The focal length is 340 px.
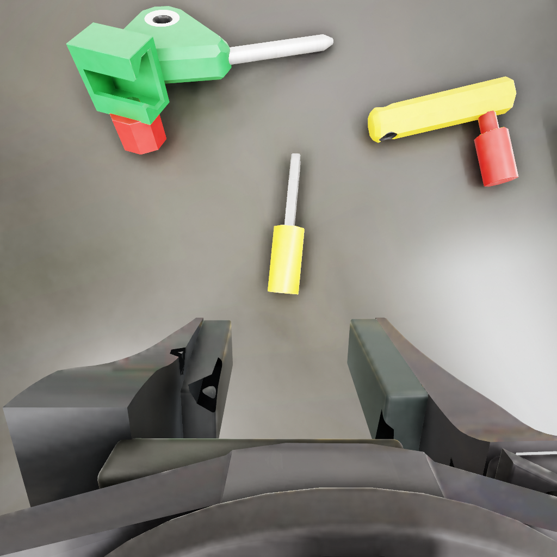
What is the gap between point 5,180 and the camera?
219 millimetres

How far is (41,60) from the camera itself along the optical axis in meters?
0.219

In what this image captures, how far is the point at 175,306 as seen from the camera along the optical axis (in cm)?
20.8

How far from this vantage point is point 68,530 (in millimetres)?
36

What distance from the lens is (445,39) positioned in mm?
199

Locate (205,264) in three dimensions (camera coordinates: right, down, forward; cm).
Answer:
(-4.4, -0.8, 20.7)

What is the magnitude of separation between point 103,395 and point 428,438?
0.239ft

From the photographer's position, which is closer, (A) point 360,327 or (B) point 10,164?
(A) point 360,327

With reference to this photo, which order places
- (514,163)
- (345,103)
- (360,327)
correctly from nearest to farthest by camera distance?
(360,327) < (514,163) < (345,103)

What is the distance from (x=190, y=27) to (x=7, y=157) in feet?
0.471

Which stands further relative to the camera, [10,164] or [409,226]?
[10,164]

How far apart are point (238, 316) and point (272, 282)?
0.113 ft

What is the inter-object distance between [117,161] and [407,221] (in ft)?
0.593

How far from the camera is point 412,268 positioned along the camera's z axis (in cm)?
19.7

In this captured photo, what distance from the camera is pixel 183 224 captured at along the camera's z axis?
20.9cm

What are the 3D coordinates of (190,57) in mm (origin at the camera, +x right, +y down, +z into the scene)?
(-46, -115, 177)

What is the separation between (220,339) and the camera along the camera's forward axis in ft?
0.359

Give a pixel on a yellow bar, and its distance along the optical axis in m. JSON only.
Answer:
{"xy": [487, 106], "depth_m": 0.181}
